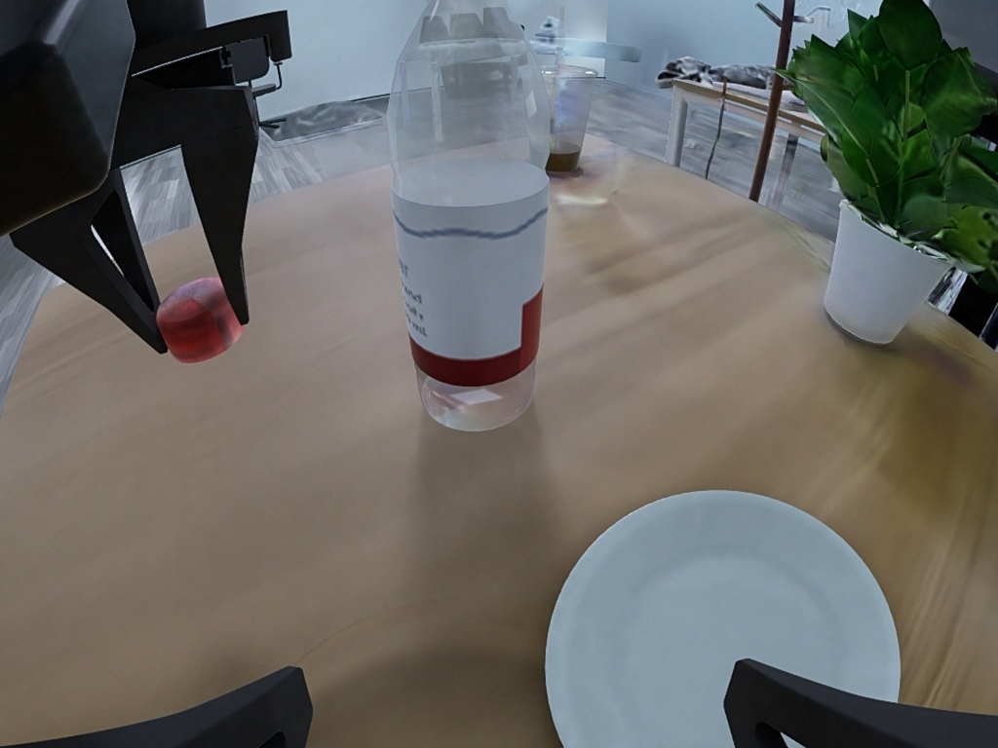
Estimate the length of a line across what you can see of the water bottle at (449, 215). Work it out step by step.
Real size: about 5.9 cm
Opposite edges: (393, 215), (547, 215)
Apparent size = 547 - 393 = 154 px
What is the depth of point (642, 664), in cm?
15.4
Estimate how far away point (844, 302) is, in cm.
29.9
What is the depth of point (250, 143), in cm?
10.1
